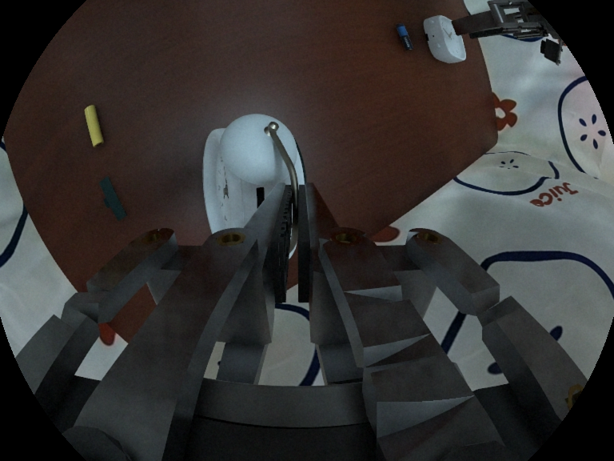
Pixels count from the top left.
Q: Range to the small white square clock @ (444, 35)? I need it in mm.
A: Approximately 217 mm.
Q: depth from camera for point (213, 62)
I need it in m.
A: Close to 0.178 m.
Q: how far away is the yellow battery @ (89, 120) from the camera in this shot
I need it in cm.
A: The camera is 13.1 cm from the yellow battery @ (89, 120).
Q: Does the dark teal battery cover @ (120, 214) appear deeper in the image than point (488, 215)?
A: No
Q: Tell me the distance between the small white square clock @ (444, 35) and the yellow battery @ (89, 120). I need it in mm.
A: approx 524 mm
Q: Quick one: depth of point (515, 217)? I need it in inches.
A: It's 7.6 in away.
